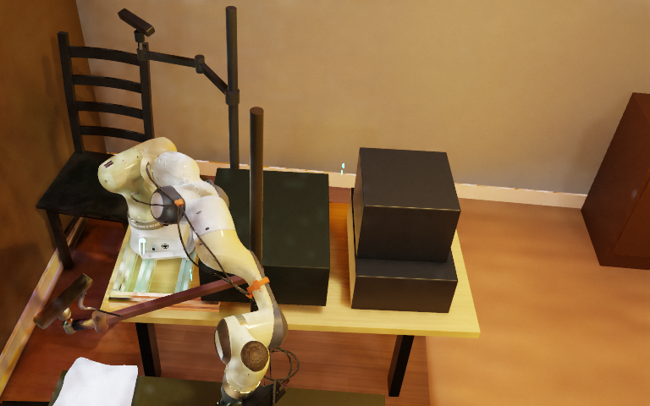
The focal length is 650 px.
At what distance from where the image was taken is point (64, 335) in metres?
2.88

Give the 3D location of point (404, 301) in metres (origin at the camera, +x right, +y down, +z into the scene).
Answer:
(0.254, 0.317, 2.072)

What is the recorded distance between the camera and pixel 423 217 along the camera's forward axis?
1939 mm

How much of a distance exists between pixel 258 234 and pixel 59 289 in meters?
1.71

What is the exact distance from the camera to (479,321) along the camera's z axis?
3078 mm

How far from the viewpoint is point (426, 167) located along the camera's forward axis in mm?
2071

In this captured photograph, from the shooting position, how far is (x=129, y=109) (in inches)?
116.75

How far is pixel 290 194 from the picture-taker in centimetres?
218.8

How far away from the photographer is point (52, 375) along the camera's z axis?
2.72 metres

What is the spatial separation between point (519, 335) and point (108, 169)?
80.74 inches

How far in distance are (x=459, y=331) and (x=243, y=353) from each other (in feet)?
2.76

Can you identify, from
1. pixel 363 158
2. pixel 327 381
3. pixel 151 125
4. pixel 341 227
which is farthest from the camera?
pixel 151 125

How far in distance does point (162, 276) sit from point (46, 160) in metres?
1.16

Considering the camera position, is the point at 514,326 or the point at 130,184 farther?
the point at 514,326

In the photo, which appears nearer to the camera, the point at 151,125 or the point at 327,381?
the point at 327,381

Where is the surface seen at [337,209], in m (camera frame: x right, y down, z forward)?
(0.047, 0.024, 2.473)

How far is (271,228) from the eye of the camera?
205.0cm
